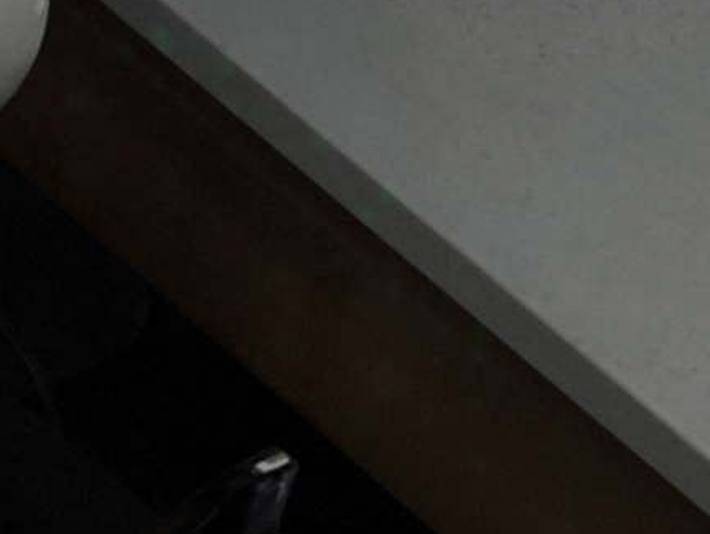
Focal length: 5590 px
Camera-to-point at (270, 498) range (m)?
2.37 m
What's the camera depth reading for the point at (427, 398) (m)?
2.45 m
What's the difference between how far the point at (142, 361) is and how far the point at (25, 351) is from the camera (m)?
0.51 m
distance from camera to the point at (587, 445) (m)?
2.37 m
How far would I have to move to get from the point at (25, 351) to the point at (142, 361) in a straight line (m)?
0.51 m
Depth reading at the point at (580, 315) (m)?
2.33 m
